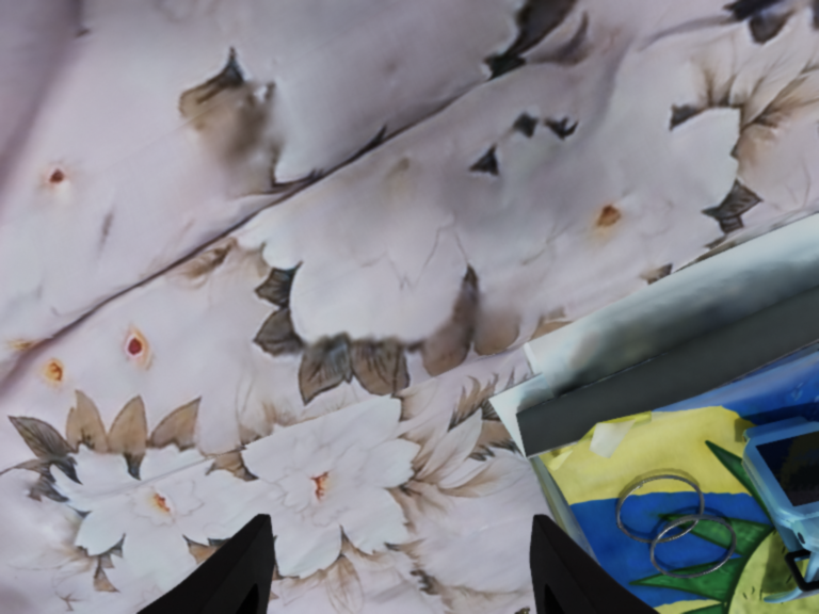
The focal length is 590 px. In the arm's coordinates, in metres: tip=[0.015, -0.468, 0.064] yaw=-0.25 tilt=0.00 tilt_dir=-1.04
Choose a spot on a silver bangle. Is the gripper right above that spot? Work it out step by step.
Silver bangle: at (621, 527)
Where the gripper would land: (404, 315)
Offset right in the image ≈ 0.113 m
Offset up in the image ≈ -0.127 m
Image right, in the arm's axes = (cos(yaw), sin(yaw)) = (cos(-0.25), sin(-0.25)) = (0.969, -0.247)
Image up, in the arm's axes = (-sin(yaw), cos(yaw)) = (0.247, 0.969)
Move = offset right × image right + offset up × image up = 0.113 × (0.969, -0.247) + (-0.127) × (0.247, 0.969) = (0.078, -0.151) m
New position = tip + move = (0.015, -0.468) + (0.078, -0.151) = (0.093, -0.619) m
Distance to move = √(0.078² + (-0.151)²) = 0.170 m
Lined up (within 0.02 m)? 0.170 ≥ 0.02, so no
